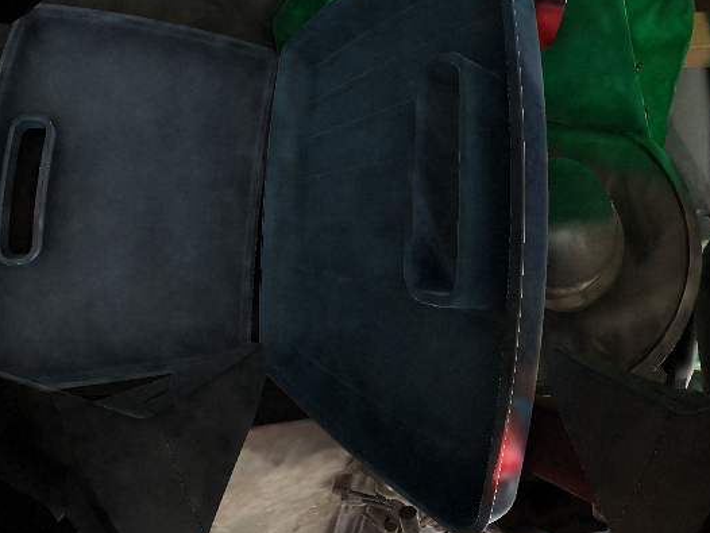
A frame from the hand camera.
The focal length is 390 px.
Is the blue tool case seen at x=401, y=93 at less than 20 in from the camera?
yes
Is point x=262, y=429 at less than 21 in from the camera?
yes
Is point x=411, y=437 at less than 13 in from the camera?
yes
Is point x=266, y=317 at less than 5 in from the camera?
no
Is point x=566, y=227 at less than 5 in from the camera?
no
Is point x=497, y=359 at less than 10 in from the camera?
yes
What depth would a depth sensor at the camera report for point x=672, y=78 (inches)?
10.7 in
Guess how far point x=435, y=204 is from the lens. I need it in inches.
6.6 in
